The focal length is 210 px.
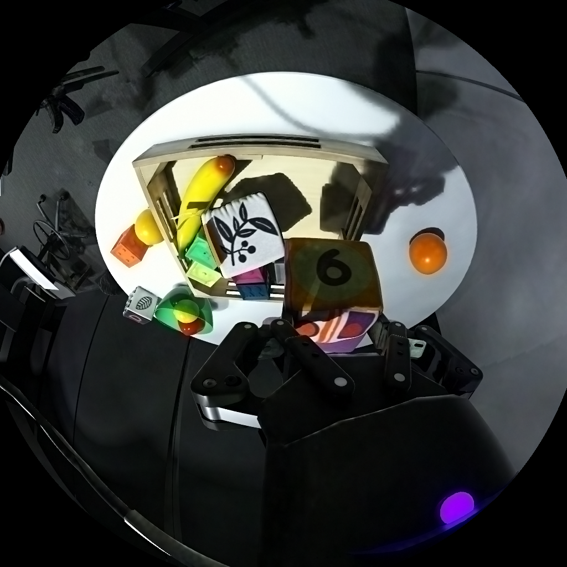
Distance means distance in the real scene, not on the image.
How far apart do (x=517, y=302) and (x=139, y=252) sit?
2.962ft

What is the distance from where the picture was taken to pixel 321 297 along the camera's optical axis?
138mm

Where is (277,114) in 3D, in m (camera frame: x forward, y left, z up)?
(0.177, 0.007, 0.186)

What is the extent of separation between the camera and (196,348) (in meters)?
1.23

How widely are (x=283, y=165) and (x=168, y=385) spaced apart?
1376mm

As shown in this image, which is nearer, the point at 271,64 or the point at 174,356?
the point at 271,64

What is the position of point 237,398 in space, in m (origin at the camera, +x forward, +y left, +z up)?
(0.069, 0.017, -0.044)

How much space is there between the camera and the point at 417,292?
0.46m

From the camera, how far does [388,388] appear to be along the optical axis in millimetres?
67

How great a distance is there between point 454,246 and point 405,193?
0.635 ft

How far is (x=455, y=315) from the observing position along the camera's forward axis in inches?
25.82

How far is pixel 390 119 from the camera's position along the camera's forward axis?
164 mm

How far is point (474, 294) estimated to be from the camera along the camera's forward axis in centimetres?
52.3

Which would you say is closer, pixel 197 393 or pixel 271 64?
pixel 197 393

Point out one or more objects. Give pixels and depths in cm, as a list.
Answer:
- lime block (207, 276): 34.4 cm
- small multicoloured box (335, 302): 13.5 cm
- chair (65, 197): 84.4 cm
- orange fruit (424, 253): 27.4 cm

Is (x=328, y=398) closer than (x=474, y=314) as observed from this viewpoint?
Yes

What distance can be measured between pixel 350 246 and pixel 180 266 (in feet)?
0.92

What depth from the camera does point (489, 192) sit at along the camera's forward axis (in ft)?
1.17
